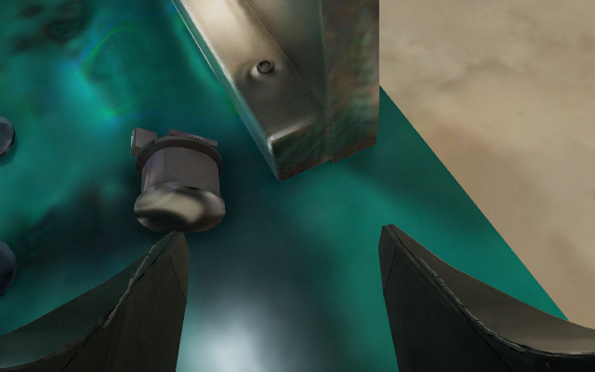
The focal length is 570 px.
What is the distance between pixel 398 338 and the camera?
13.5 centimetres

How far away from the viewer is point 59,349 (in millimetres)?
76

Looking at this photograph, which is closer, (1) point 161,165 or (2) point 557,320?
(2) point 557,320

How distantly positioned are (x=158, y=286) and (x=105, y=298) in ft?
0.073

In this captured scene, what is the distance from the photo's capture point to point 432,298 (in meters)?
0.104

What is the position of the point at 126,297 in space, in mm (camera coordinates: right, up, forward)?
(-30, -20, 102)

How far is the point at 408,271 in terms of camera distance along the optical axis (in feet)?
0.395

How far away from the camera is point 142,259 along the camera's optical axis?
0.123 m

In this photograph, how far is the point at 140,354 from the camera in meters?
0.110

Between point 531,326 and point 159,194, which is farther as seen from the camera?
point 159,194

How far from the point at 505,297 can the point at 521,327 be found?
15 millimetres

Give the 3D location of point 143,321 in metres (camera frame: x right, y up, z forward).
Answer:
(-0.030, -0.026, 0.111)

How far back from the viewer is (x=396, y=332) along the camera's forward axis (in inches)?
5.37

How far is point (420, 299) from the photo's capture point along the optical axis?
11.2cm

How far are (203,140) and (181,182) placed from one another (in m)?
0.022

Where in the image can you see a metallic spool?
[165,174]

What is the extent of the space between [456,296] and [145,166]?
146 mm

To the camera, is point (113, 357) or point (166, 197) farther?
point (166, 197)
